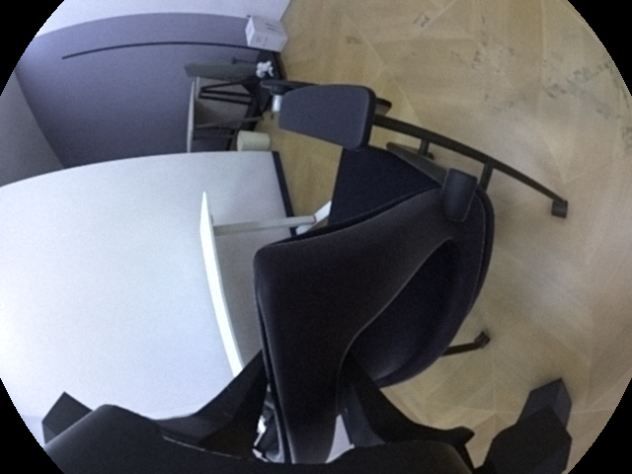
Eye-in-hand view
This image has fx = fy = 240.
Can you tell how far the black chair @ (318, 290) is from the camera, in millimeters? 86 millimeters
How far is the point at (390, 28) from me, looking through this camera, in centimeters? 79.3 centimeters
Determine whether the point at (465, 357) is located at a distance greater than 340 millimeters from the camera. yes
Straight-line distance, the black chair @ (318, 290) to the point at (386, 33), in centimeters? 129.4 centimeters
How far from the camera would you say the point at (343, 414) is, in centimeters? 155.3 centimeters
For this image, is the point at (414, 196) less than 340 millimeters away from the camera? yes
